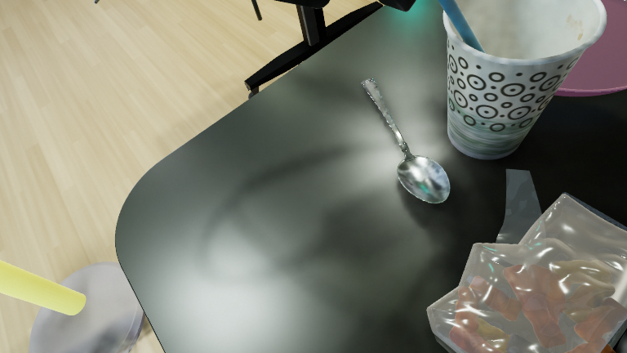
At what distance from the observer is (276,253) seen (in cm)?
29.3

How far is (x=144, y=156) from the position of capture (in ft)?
4.580

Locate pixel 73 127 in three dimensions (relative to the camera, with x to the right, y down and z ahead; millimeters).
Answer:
(-1003, -206, 1561)

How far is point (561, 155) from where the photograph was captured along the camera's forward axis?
0.297 meters

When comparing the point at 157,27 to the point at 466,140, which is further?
the point at 157,27

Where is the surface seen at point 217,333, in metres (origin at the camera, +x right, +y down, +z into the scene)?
(-0.068, 0.112, 0.267)

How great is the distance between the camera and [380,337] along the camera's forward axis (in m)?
0.247

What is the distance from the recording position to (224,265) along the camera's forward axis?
29.5 centimetres

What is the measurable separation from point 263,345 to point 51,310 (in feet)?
3.674

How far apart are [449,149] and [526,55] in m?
0.090

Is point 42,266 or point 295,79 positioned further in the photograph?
point 42,266

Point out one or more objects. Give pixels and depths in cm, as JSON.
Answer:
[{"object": "silver spoon", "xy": [430, 184], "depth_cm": 29.6}]

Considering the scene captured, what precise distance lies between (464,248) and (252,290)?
0.158 m

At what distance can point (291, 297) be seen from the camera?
272mm

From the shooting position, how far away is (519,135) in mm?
276

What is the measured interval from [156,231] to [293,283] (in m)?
0.133

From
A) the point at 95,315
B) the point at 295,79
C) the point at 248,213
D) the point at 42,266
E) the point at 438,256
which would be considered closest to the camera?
the point at 438,256

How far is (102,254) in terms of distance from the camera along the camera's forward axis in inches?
46.91
